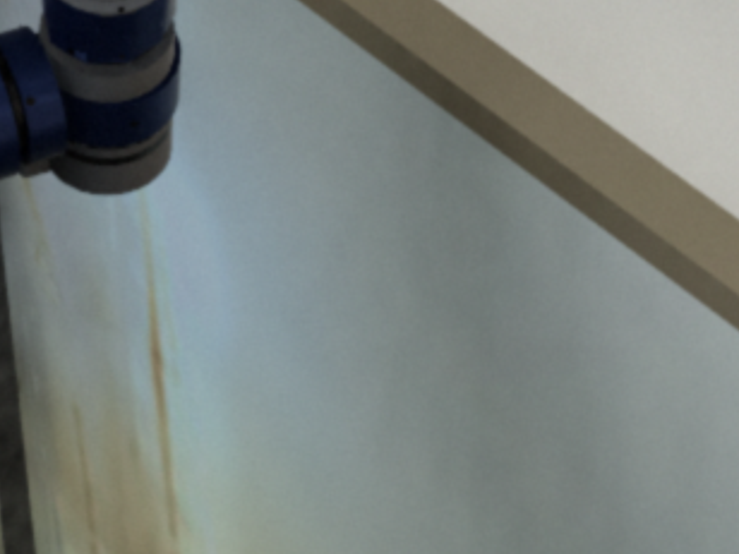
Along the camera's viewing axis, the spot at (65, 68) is seven feet out.
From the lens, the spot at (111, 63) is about seven feet away.
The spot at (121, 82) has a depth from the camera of seven feet.
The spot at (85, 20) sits seven feet from the camera.
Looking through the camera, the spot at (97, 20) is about seven feet away.
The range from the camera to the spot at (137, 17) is seven feet.
